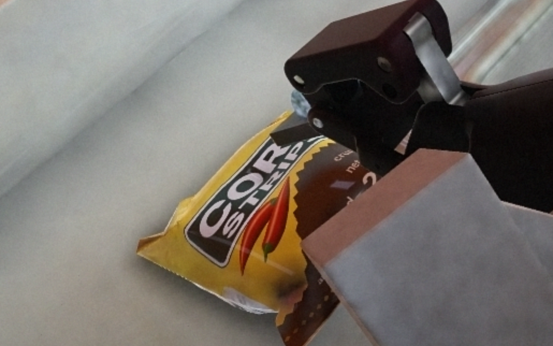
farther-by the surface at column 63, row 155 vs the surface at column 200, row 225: 7.6 cm
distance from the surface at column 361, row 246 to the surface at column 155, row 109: 33.5 cm
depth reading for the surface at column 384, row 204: 16.6 cm
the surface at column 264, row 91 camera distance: 48.2 cm
